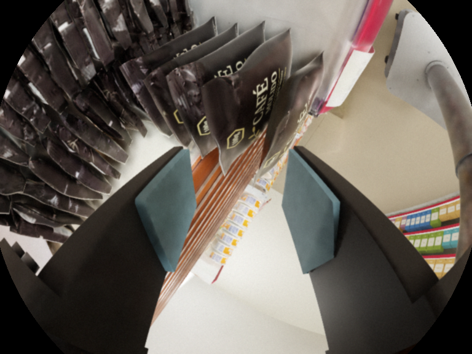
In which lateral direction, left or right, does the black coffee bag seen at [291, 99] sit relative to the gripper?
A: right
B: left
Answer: A
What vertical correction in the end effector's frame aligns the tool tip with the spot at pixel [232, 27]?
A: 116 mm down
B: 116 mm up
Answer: B
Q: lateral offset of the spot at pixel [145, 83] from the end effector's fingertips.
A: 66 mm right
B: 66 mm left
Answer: B
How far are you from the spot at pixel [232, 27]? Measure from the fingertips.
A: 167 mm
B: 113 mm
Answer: A
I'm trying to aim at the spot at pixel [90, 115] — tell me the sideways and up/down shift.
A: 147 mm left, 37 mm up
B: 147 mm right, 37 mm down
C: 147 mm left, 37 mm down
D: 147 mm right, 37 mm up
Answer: A
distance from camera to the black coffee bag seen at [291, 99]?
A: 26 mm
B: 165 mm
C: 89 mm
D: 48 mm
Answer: C
